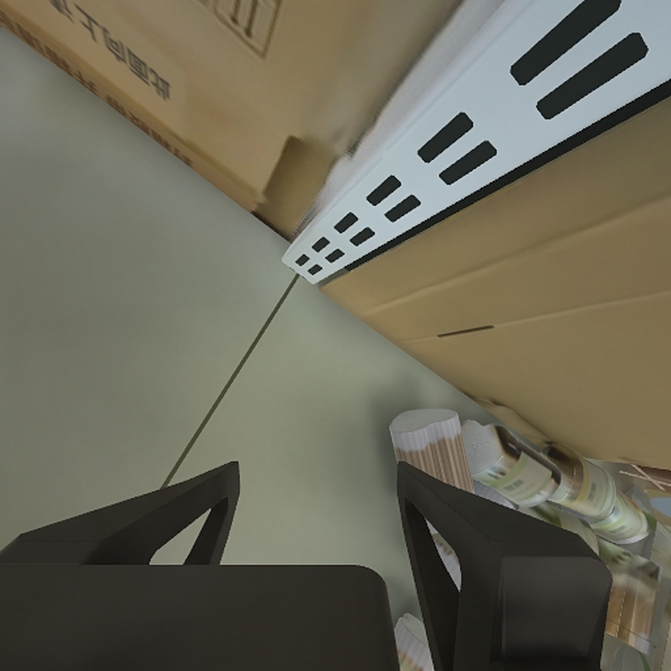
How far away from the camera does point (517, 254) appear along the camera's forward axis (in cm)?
13.8

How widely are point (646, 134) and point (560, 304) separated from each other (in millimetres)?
80

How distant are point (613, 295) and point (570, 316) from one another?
0.023m

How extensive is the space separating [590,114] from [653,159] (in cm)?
3.3

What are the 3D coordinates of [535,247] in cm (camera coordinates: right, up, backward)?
(8.0, 3.5, -13.0)

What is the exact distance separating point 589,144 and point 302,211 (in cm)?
14.2

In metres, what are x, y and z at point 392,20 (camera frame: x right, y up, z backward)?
(0.017, 0.094, -0.097)

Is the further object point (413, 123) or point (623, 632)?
point (623, 632)

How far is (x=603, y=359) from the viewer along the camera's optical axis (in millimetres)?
173

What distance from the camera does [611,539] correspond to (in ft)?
1.147

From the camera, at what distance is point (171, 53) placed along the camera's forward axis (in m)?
0.141

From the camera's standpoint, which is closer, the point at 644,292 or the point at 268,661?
the point at 268,661

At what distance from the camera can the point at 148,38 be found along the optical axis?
5.53 inches

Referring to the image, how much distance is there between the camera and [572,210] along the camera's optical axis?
0.111 m

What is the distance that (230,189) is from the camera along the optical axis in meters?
0.213

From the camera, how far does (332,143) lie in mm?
146

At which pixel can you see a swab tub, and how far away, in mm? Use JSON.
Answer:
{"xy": [517, 484], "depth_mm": 263}
